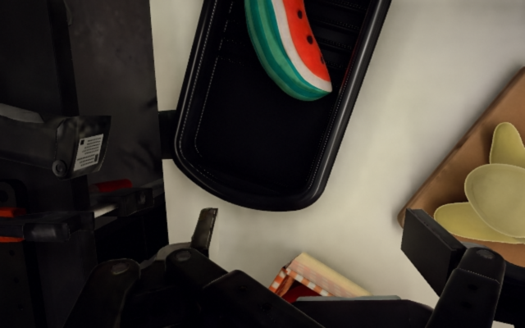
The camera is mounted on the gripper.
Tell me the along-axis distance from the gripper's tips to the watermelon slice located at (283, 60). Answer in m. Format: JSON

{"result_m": 0.139}

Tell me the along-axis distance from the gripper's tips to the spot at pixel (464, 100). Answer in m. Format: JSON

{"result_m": 0.145}

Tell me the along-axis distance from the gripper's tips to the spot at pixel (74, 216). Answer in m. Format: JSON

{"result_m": 0.095}

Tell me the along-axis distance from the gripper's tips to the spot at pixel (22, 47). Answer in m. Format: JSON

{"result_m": 0.154}

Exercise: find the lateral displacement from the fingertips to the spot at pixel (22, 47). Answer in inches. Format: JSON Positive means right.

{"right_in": -8.4}

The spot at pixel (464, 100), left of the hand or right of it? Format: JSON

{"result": "right"}

